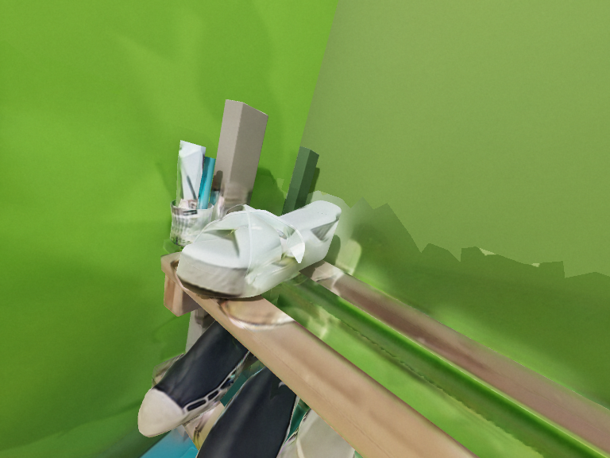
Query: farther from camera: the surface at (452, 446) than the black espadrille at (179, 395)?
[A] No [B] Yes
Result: [A] No
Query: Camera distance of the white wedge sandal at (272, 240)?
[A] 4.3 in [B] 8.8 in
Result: [B] 8.8 in
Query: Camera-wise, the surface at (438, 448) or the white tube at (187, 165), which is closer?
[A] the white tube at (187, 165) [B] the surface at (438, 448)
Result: [B] the surface at (438, 448)
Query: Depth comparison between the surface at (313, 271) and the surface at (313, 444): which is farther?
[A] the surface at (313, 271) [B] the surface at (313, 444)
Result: [A] the surface at (313, 271)
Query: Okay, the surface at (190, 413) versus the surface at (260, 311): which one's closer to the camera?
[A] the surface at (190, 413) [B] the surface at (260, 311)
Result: [B] the surface at (260, 311)
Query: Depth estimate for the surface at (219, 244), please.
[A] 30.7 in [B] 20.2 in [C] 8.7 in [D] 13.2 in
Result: [C] 8.7 in
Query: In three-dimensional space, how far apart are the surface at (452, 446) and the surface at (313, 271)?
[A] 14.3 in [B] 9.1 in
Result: [B] 9.1 in
